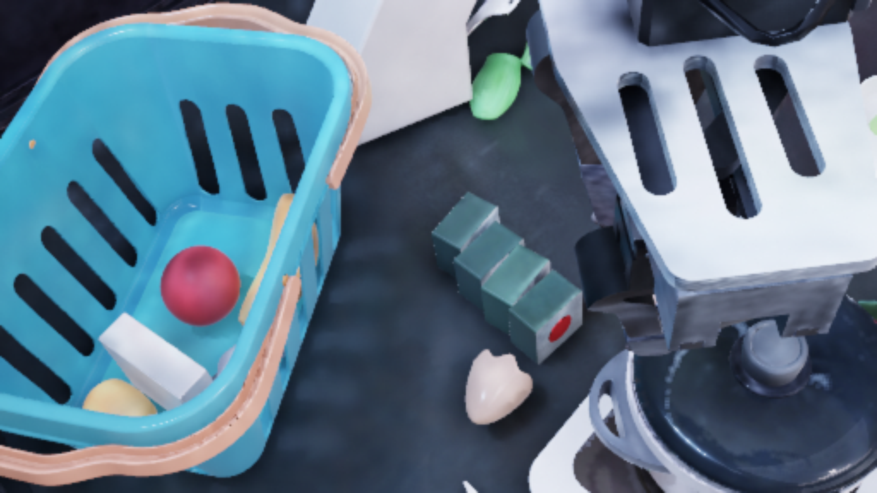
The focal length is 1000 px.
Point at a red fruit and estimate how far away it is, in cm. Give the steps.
Pixel: (201, 269)
Edge pixels: (171, 314), (229, 256)
Span in pixels = sqrt((229 - 171)^2 + (314 - 256)^2) = 82 px
Actual span: about 4.6 cm
Distance from the camera = focal length * actual span / span in pixels = 1000 * 4.6 / 82 = 56.1 cm
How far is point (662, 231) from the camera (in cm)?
19.4
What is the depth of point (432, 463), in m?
0.54
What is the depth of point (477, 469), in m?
0.53
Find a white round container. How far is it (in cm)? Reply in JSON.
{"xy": [617, 372], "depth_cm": 46.2}
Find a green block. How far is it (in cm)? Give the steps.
Pixel: (499, 242)
Edge pixels: (461, 294), (505, 227)
Span in pixels = sqrt((505 - 461)^2 + (294 - 227)^2) = 80 px
Actual span: about 4.8 cm
Distance from the camera = focal length * actual span / span in pixels = 1000 * 4.8 / 80 = 60.0 cm
